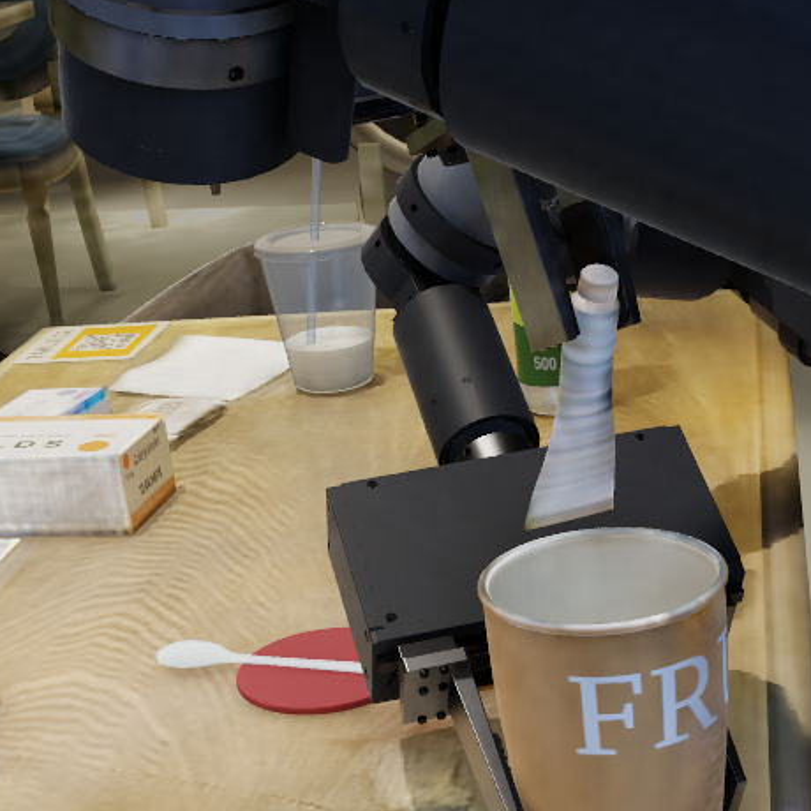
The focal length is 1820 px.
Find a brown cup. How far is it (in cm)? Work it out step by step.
Location: (587, 734)
Edge pixels: (502, 726), (728, 726)
Apparent span = 728 − 502 = 226 px
True span ≈ 8.2 cm
Depth = focal length × true span / apparent span = 1820 × 8.2 / 226 = 66.0 cm
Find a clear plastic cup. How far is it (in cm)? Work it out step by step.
Location: (342, 349)
Edge pixels: (280, 331), (375, 305)
Apparent span = √((375 − 280)² + (331 − 305)²) = 98 px
True span ≈ 7.1 cm
Depth = focal length × true span / apparent span = 1820 × 7.1 / 98 = 131.9 cm
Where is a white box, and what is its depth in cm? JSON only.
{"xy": [101, 489], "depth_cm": 107.8}
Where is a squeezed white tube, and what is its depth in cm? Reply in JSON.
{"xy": [580, 464], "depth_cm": 64.5}
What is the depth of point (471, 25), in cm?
37.4
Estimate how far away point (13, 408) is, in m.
1.272
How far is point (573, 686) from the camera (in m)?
0.627
